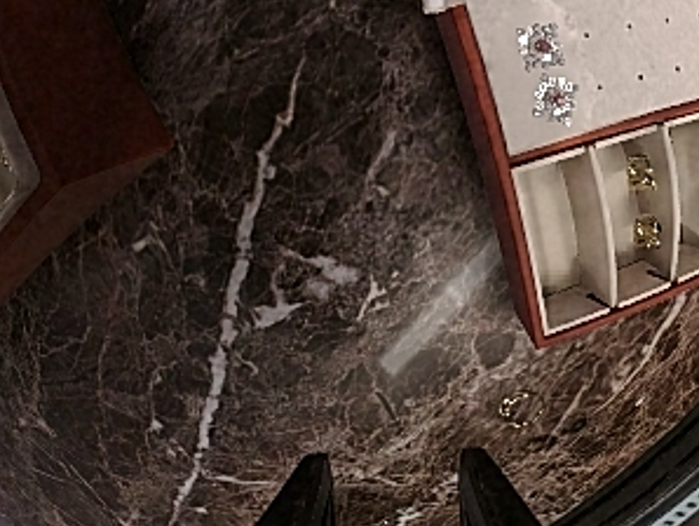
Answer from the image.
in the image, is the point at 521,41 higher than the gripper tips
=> Yes
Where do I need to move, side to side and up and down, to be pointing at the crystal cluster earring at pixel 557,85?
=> 4.3 centimeters right, 8.4 centimeters up
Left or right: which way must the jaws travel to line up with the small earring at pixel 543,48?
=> Right
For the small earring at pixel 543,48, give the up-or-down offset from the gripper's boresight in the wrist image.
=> 9.3 centimeters up
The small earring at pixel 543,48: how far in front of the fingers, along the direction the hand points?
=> ~4.1 centimeters
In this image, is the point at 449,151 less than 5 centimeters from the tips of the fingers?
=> No
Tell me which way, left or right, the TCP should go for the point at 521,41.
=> Right
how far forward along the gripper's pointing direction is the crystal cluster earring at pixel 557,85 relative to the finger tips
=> ~4.2 centimeters
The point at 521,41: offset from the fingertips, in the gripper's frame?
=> 3.3 centimeters right, 9.5 centimeters up, 4.3 centimeters forward
